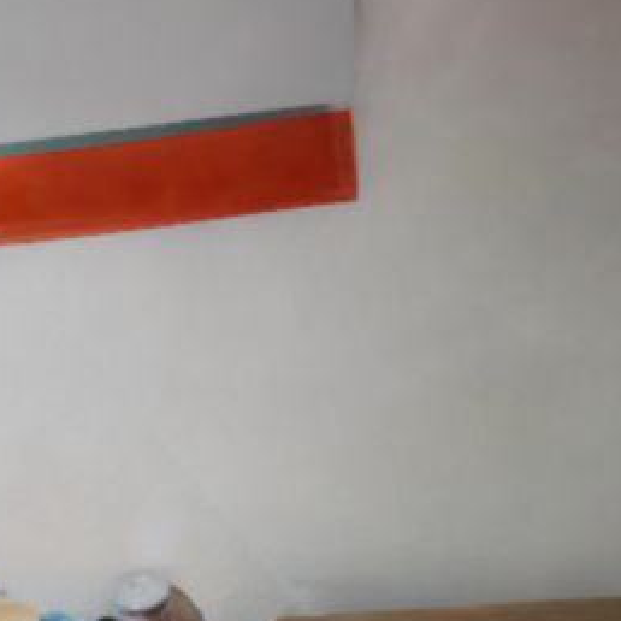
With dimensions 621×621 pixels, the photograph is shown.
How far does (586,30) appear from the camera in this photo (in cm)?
130.6

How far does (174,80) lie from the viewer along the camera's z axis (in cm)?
128.1

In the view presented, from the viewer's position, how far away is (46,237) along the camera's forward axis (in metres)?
1.339

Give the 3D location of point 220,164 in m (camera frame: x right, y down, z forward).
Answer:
(-0.119, -0.183, 1.324)

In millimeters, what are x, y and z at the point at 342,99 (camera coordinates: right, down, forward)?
(36, -256, 1306)

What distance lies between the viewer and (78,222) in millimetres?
1335

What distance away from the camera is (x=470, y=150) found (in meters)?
1.347

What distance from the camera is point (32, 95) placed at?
1.273 metres

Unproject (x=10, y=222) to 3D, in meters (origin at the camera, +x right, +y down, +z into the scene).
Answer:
(-0.400, -0.115, 1.329)

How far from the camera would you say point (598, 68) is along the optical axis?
4.342ft

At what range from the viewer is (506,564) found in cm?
158.9

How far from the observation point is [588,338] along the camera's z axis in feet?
4.776
